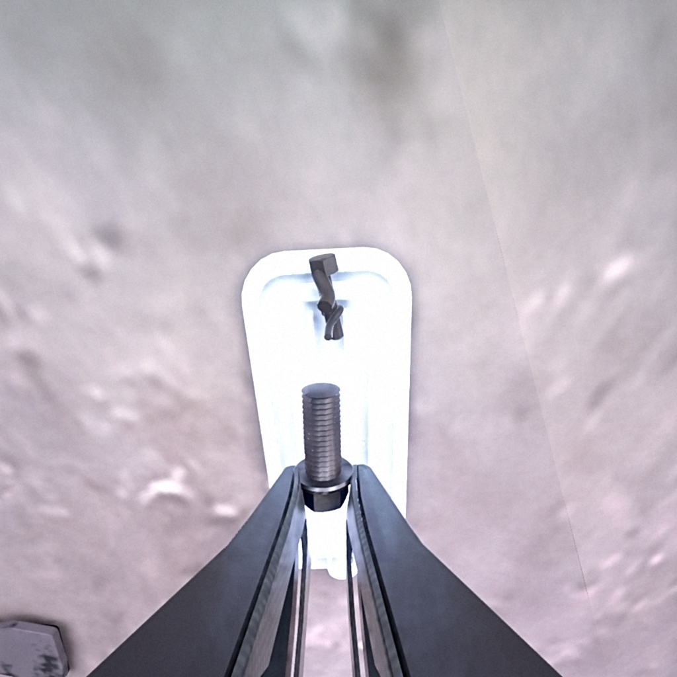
the bolt seen at (325,469) depth estimate: 88 mm.
the surface at (668,632) z distance from camera: 172 mm.
camera depth of the dark metal scrap seen at (326,305): 85 mm.
the surface at (371,525) camera depth: 68 mm.
